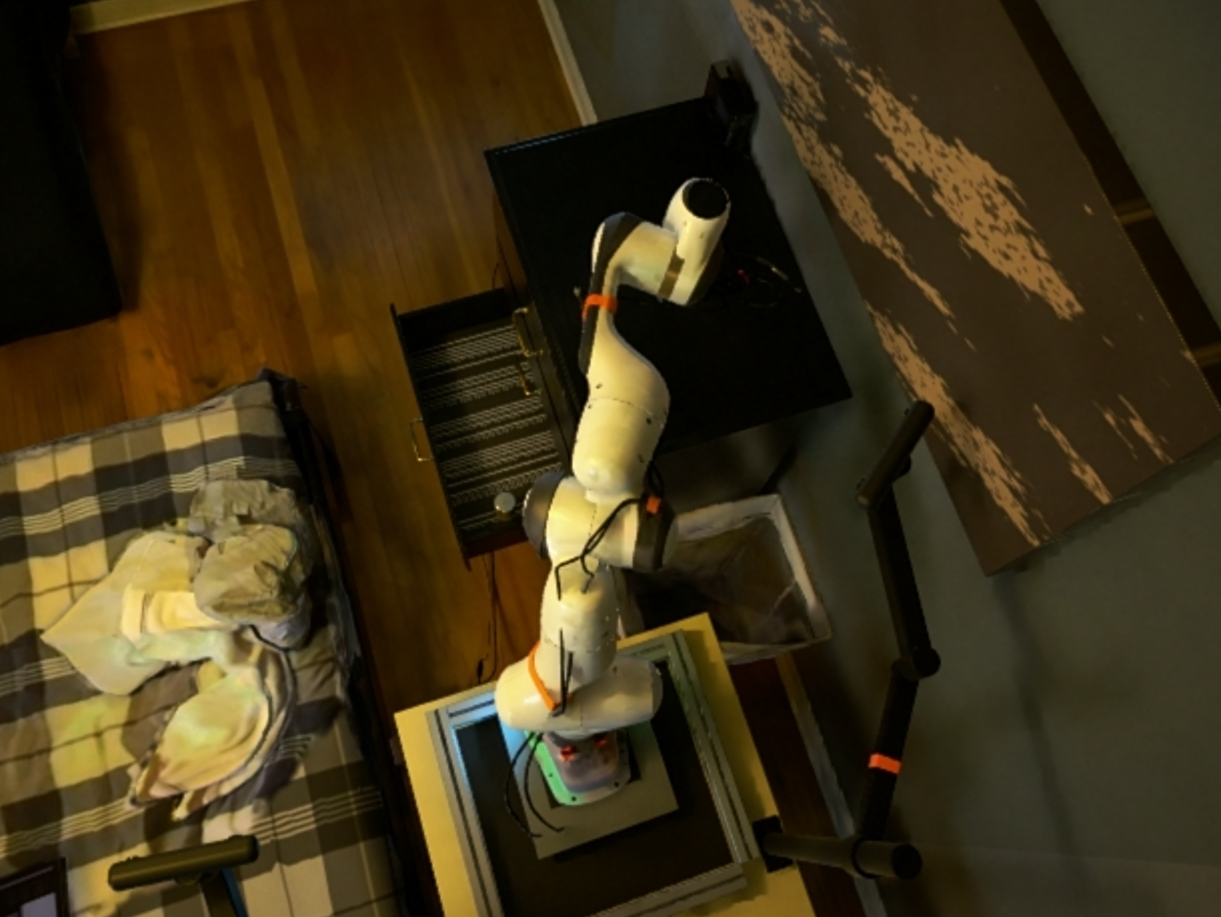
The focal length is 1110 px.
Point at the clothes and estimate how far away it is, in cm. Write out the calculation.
Position in the image: (233, 577)
Edges: (134, 542), (285, 732)
Span in the image = √((285 - 134)² + (732 - 542)²) = 243 px
Real span ≈ 51.9 cm
Depth = focal length · real span / span in the image = 1110 · 51.9 / 243 = 237.1 cm
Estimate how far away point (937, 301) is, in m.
1.497
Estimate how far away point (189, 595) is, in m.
2.259
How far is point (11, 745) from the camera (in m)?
2.216
